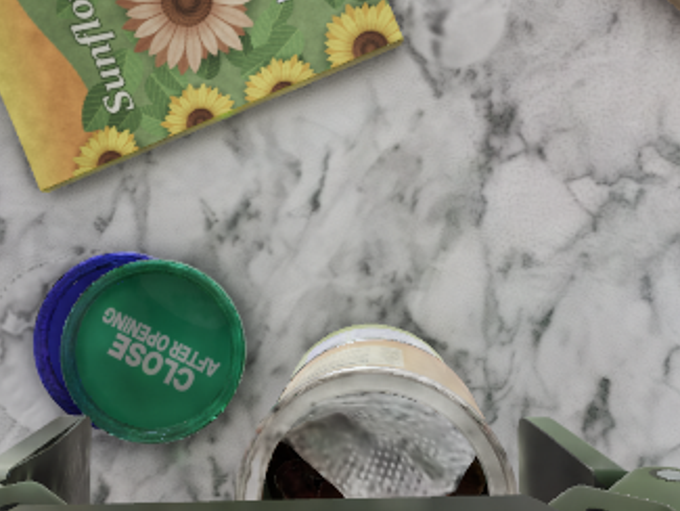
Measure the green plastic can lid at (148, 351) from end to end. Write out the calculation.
True span ≈ 8.7 cm
Edge pixels: (60, 351), (246, 351)
Apparent span = 246 − 60 = 186 px
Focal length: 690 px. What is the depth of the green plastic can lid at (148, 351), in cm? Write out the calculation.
Distance from the camera = focal length × true span ÷ apparent span = 690 × 8.7 ÷ 186 = 32.3 cm
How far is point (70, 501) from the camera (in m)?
0.123
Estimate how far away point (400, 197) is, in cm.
33.3
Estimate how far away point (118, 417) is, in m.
0.325
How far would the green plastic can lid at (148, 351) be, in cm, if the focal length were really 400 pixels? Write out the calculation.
Distance from the camera = focal length × true span ÷ apparent span = 400 × 8.7 ÷ 186 = 18.7 cm
